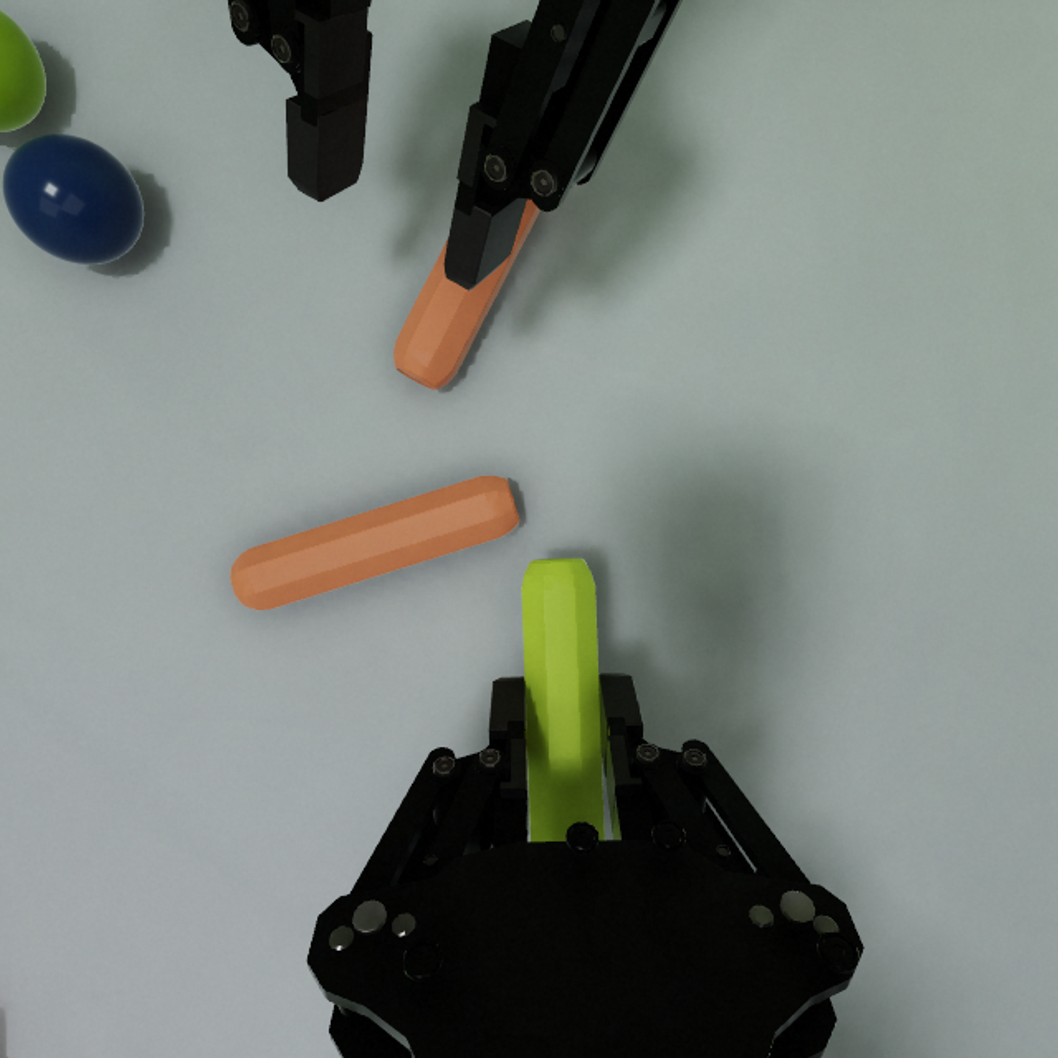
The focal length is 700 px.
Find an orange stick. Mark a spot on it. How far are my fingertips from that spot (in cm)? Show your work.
Where the fingertips would meet: at (561, 693), depth ≈ 18.3 cm
Orange stick: at (362, 534), depth ≈ 19.8 cm
Forward = object depth - fingertip depth = 19.8 - 18.3 = 1.5 cm
Right of the fingertips ≈ -5.5 cm
Down from the fingertips ≈ -4.1 cm
Distance = √(forward² + right² + down²) = √(1.5² + (-5.5)² + (-4.1)²) = 7.0 cm
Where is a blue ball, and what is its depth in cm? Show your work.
Position in the image: (73, 212)
Edges: (46, 252), (100, 145)
Size in pixels = √((100 - 46)² + (252 - 145)²) = 120 px
Actual size ≈ 3.3 cm
Distance = focal length × actual size / size in pixels = 700 × 3.3 / 120 = 19.2 cm
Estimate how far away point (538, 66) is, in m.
0.117
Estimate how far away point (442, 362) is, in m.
0.200
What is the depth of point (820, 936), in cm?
11.0
